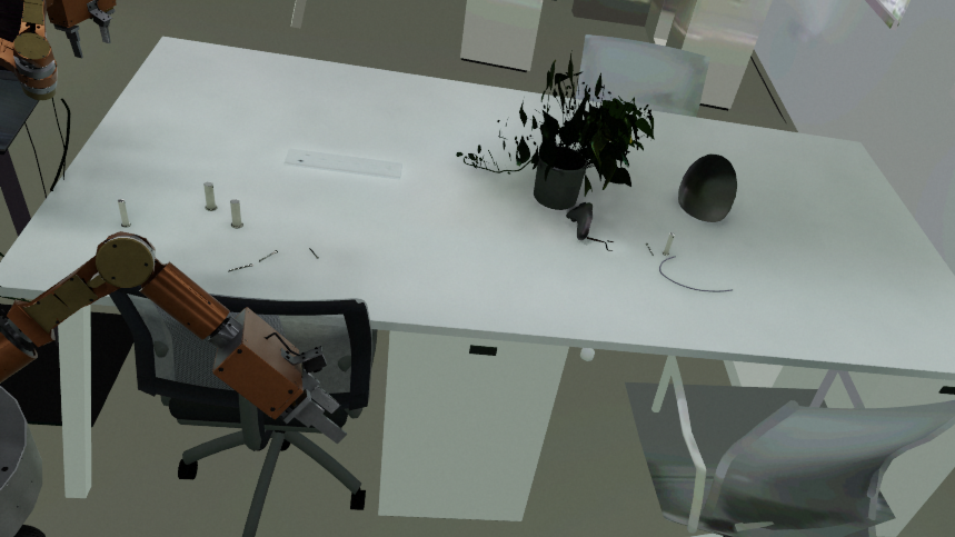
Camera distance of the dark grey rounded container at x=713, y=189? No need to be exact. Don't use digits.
two hundred thirteen centimetres
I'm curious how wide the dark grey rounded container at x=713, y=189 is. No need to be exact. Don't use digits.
sixteen centimetres
